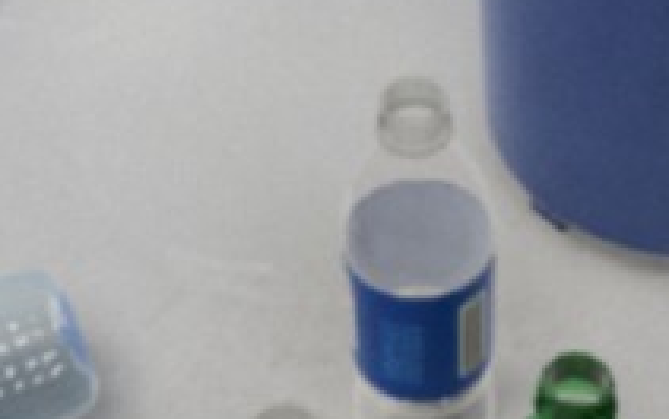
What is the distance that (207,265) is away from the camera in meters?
0.97

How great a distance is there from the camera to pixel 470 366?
811 mm

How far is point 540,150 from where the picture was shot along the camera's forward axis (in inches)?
36.57

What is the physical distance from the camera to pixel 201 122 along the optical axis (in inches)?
40.79

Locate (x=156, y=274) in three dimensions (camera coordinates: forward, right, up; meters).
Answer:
(0.970, -0.090, -0.033)

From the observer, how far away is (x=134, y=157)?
1022mm

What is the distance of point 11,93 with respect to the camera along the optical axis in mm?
1058

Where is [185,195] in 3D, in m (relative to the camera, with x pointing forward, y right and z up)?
(1.003, -0.079, 0.008)

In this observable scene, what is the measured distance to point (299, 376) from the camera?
925 mm

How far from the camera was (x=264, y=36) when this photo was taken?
1.08m

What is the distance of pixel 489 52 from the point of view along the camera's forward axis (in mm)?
934

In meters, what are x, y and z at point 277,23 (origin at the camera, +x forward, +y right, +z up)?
(1.082, -0.033, 0.106)
